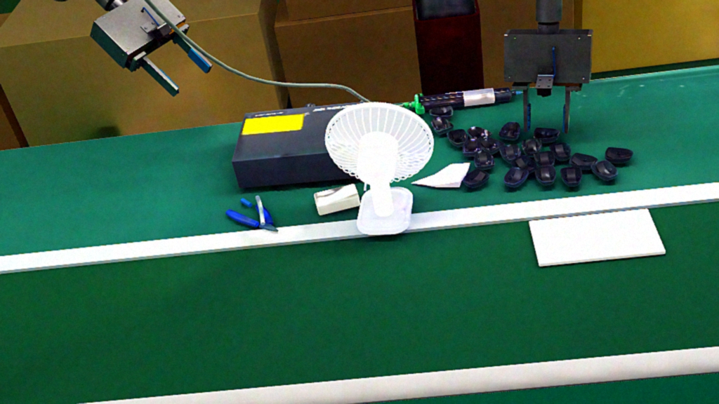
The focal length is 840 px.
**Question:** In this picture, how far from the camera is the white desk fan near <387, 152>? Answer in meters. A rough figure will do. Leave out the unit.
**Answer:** 1.3

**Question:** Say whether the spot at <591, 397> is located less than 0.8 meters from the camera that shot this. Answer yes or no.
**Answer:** No

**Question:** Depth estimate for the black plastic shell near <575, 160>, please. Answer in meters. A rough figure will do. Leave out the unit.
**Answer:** 1.4

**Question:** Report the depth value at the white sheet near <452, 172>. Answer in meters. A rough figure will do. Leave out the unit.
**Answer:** 1.4

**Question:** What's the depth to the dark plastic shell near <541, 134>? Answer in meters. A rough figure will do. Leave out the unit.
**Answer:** 1.5

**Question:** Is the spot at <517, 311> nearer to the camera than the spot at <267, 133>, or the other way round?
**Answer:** spot at <517, 311>

